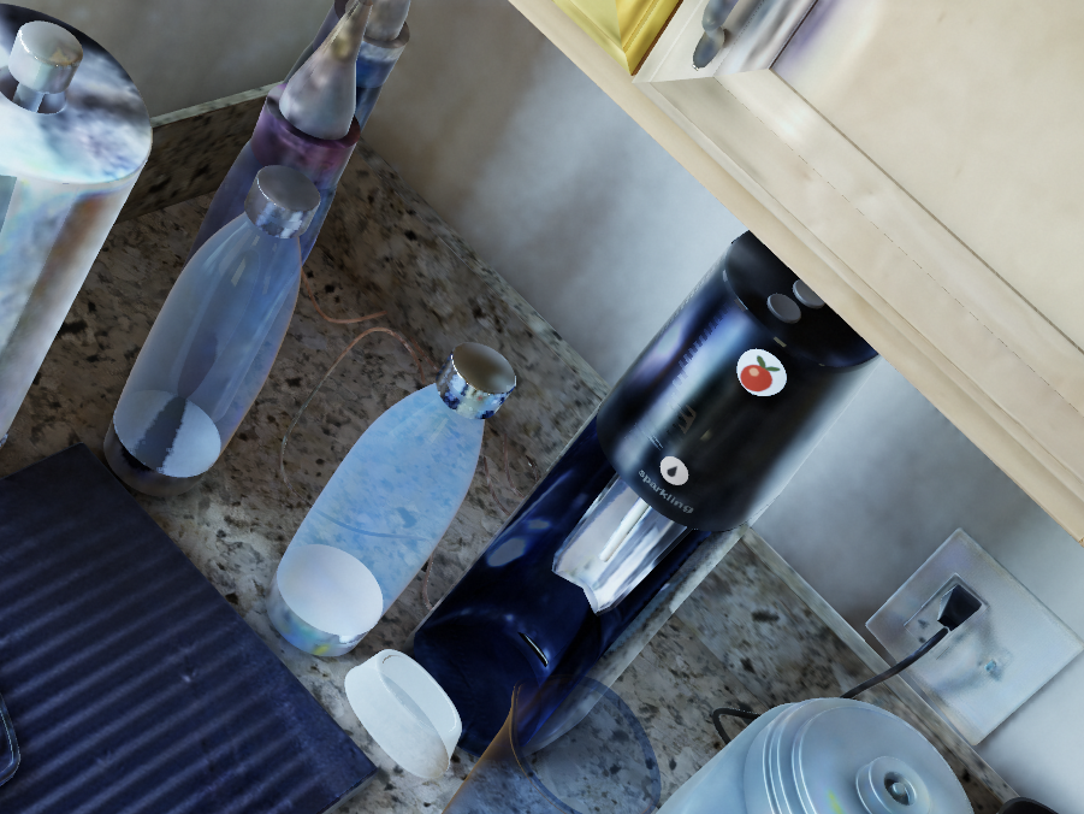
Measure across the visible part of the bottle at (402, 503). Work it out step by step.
Physical size ~ 8.2 cm
Edge pixels: (341, 462), (445, 532)
Size in pixels = sqrt((445 - 341)**2 + (532 - 462)**2) = 125 px
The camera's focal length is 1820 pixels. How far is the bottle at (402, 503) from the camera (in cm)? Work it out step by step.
Distance from the camera = focal length * physical size / size in pixels = 1820 * 8.2 / 125 = 119.4 cm
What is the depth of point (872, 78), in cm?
89.9
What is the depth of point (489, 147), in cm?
146.0
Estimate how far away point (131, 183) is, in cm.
106.4
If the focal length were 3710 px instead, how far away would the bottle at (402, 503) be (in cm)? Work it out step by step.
Distance from the camera = focal length * physical size / size in pixels = 3710 * 8.2 / 125 = 243.4 cm
